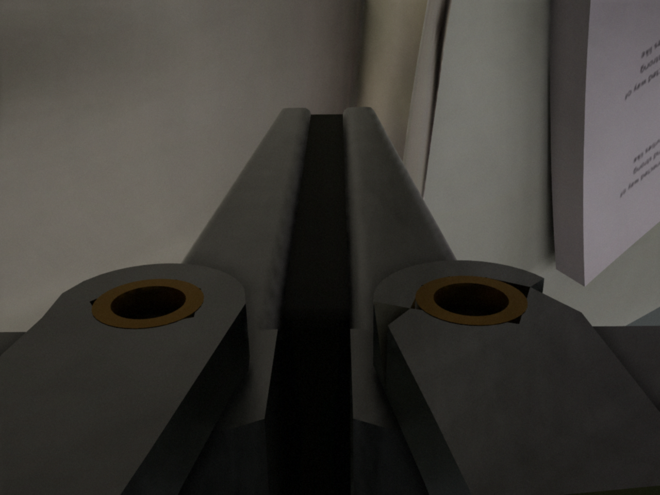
Query: distance the surface at (x=349, y=32) and the surface at (x=403, y=182)
In millimetres, please. Number only.
Result: 207
Query: Distance from camera to the surface at (x=158, y=73): does it exceed 600mm?
Result: No
Query: Tell me how far it is between the surface at (x=158, y=73) and the surface at (x=397, y=11). In millimetres, please. Number only.
Result: 79
Query: What's the distance to the surface at (x=490, y=102) from the camera position? In millimetres, please. Number only.
Result: 344
